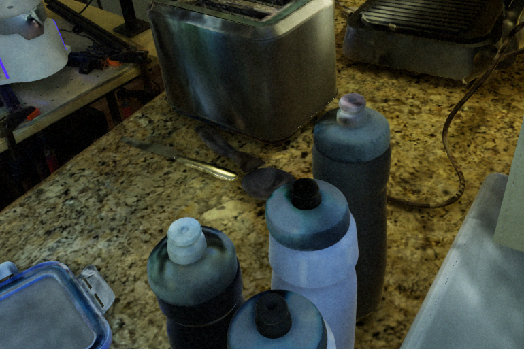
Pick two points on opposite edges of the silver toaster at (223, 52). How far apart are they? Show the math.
True span ≈ 28.7 cm
Edge pixels: (153, 39), (336, 73)
Span in the image = √((336 − 153)² + (73 − 39)²) = 186 px
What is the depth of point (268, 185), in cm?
79.4
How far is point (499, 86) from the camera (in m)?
0.955
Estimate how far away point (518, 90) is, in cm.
94.1
